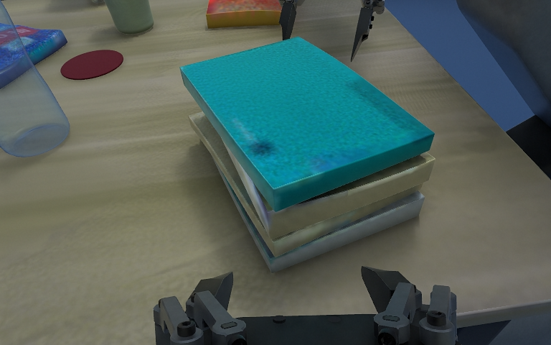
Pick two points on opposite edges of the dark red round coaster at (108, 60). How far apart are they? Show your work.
True size ≈ 9.2 cm
Edge pixels: (60, 71), (123, 58)
Size in the image = √((123 − 60)² + (71 − 58)²) = 64 px
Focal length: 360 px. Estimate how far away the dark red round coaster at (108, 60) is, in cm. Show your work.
Depth = focal length × true size ÷ size in the image = 360 × 9.2 ÷ 64 = 51.7 cm
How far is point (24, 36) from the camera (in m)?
0.58
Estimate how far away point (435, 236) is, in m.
0.30
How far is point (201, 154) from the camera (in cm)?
39.1
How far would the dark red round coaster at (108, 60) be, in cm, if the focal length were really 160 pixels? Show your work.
Depth = focal length × true size ÷ size in the image = 160 × 9.2 ÷ 64 = 23.0 cm
